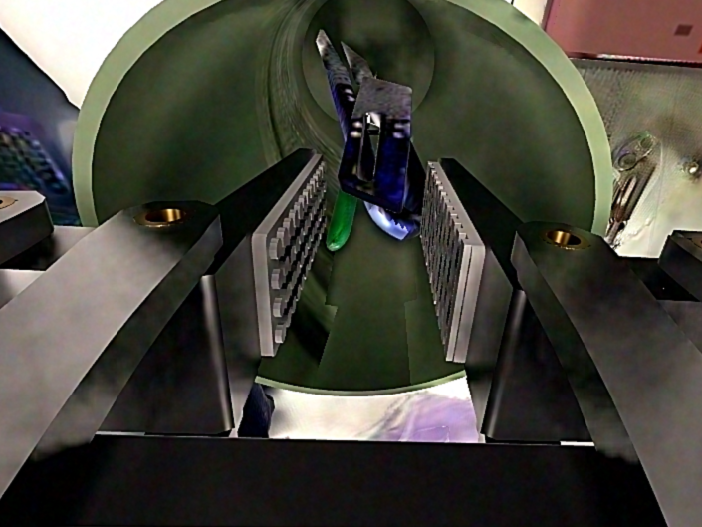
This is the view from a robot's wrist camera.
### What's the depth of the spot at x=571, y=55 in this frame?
Roughly 173 millimetres.

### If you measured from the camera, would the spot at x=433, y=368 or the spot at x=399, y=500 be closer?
I'd say the spot at x=399, y=500.

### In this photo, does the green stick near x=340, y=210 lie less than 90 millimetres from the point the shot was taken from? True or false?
False.

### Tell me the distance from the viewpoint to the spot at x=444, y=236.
71 millimetres, roughly.

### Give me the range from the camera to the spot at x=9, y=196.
About 51 millimetres.

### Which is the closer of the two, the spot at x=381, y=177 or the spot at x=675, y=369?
The spot at x=675, y=369 is the nearer one.

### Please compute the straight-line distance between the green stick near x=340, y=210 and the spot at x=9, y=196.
Estimated: 90 millimetres.

